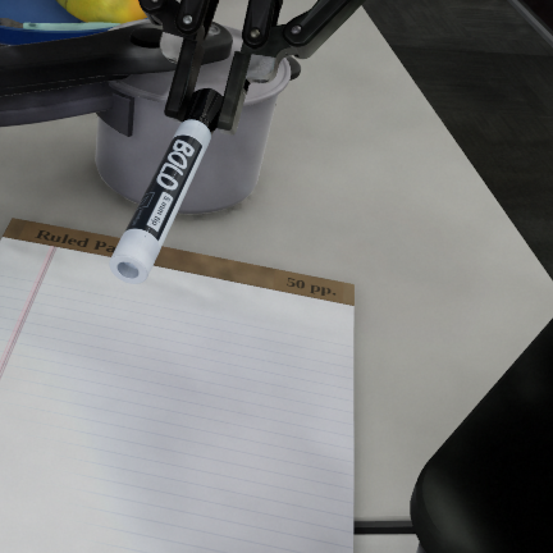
- Tell me how wide the marker near [188, 144] is. Give it in inches. Just the number.
= 0.6
- distance from camera to the marker near [188, 144]? Give it in inches. Just the number.
= 17.8
